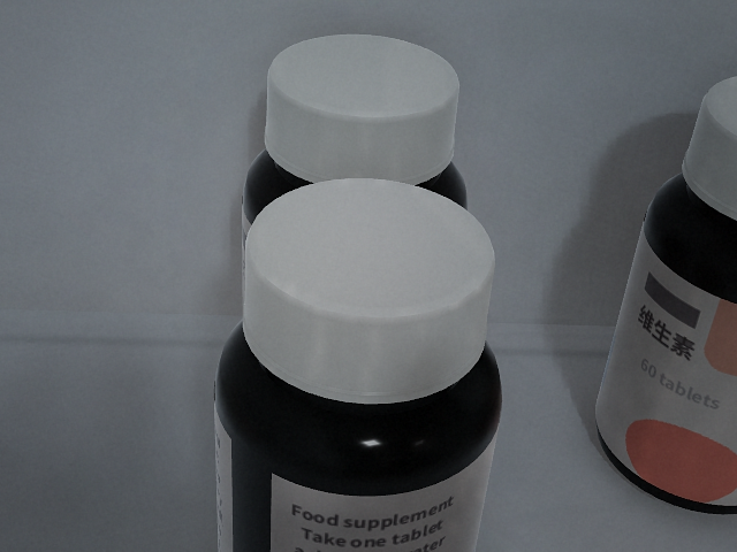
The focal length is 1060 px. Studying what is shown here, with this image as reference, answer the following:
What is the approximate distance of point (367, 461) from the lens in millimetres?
194

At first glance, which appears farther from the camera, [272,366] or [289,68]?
[289,68]

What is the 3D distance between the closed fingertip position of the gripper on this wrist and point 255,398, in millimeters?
129

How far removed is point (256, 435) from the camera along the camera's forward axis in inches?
7.85

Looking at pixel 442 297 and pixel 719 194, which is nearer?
pixel 442 297

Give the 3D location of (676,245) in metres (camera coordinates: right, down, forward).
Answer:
(0.075, -0.007, 0.261)

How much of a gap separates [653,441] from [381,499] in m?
0.116

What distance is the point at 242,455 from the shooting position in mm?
205

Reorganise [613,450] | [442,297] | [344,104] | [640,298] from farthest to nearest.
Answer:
[613,450] → [640,298] → [344,104] → [442,297]

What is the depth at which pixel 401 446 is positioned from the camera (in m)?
0.195

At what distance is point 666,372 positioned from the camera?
0.901 feet

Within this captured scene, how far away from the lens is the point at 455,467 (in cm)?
20.2

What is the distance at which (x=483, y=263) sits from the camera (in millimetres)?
194

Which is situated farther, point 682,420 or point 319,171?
point 682,420

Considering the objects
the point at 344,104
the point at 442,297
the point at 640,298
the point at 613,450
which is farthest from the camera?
the point at 613,450

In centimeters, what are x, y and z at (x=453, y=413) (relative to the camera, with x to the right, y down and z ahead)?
(1.6, 2.6, 20.1)

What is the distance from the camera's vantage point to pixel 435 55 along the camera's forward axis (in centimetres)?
26.8

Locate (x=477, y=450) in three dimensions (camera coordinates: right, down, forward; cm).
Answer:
(2.1, 3.4, 20.5)

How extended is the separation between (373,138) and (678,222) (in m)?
0.080

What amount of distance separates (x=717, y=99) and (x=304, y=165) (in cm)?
10.0

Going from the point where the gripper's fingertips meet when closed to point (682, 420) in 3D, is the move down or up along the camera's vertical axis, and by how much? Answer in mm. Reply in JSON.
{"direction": "down", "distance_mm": 30}

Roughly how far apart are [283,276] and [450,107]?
8.4 cm

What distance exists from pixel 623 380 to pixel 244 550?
12.2cm

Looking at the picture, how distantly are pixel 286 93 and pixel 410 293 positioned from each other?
0.081m

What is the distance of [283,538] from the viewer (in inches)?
8.20

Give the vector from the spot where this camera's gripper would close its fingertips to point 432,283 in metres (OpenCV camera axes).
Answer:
(0.018, -0.007, 0.114)
